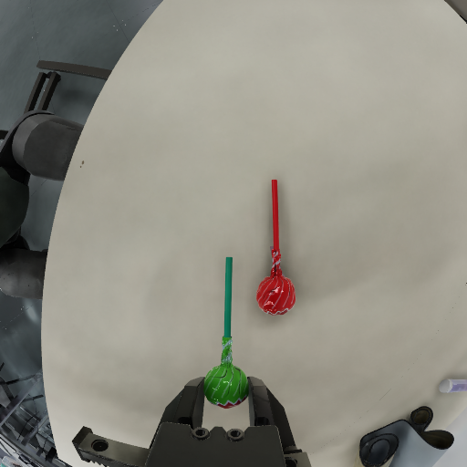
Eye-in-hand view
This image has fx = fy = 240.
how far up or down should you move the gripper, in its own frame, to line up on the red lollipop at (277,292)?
The gripper should go 5.6 centimeters up.
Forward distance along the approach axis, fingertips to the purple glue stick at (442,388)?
6.2 centimeters along the approach axis.
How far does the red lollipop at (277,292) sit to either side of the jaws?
From here, 3.2 centimeters right.
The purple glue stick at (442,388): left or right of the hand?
The answer is right.
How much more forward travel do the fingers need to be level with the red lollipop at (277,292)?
1.3 centimeters in the pointing direction.
